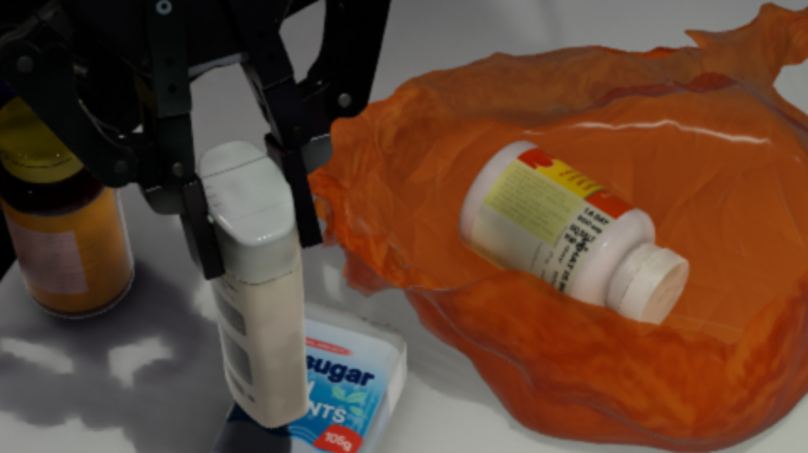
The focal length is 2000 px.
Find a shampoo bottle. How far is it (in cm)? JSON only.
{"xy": [279, 348], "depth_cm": 72.0}
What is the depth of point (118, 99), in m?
1.142
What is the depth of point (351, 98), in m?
0.673
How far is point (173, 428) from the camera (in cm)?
86.9
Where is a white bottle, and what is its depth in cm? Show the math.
Location: (565, 213)
Opposite edges: (473, 180), (620, 269)
Apparent size = sqrt((620 - 473)^2 + (269 - 180)^2) = 172 px
Real size ≈ 7.7 cm
Distance from the camera = focal length * real size / apparent size = 2000 * 7.7 / 172 = 89.5 cm
